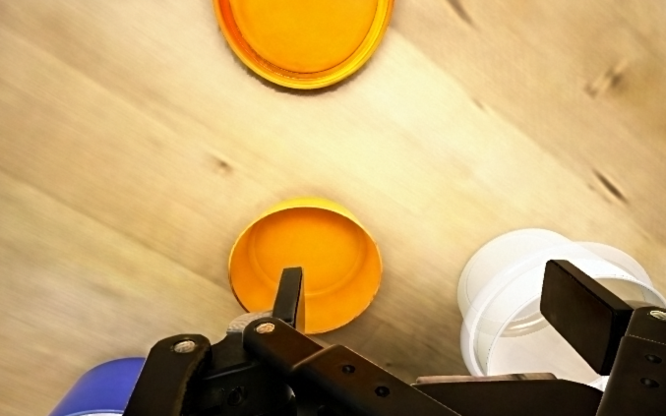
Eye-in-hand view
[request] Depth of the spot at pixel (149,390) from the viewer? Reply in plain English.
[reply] Its depth is about 86 mm.
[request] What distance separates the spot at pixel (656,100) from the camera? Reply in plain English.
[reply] Roughly 224 mm from the viewpoint.
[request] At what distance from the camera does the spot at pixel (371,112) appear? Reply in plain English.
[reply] Somewhere near 219 mm.
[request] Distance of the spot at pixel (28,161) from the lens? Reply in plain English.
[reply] That's 219 mm.
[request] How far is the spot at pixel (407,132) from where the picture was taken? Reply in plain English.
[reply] 223 mm from the camera.
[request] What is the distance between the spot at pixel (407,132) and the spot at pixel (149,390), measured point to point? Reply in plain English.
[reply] approx 174 mm
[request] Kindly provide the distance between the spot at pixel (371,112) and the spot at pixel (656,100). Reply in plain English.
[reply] 147 mm
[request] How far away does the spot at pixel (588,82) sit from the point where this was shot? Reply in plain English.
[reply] The depth is 219 mm.
